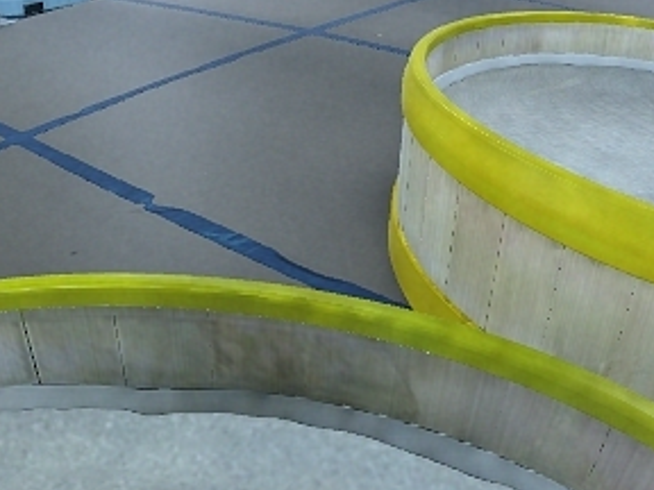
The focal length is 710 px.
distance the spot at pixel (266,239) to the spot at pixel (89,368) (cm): 13
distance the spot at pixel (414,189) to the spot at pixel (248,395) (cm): 10
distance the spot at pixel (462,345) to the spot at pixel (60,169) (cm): 24
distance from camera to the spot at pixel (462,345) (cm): 11
